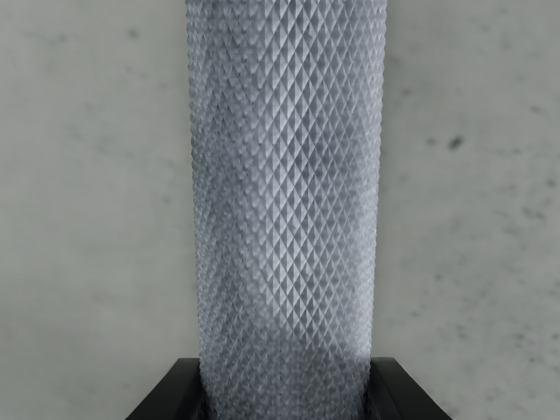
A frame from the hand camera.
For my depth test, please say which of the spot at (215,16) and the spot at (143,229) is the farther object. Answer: Comparing the spot at (143,229) and the spot at (215,16), the more distant object is the spot at (143,229).
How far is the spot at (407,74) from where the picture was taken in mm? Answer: Along the camera's viewing axis, the spot at (407,74) is 148 millimeters out.
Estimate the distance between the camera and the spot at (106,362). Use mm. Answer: From the lens, the spot at (106,362) is about 178 millimeters away.
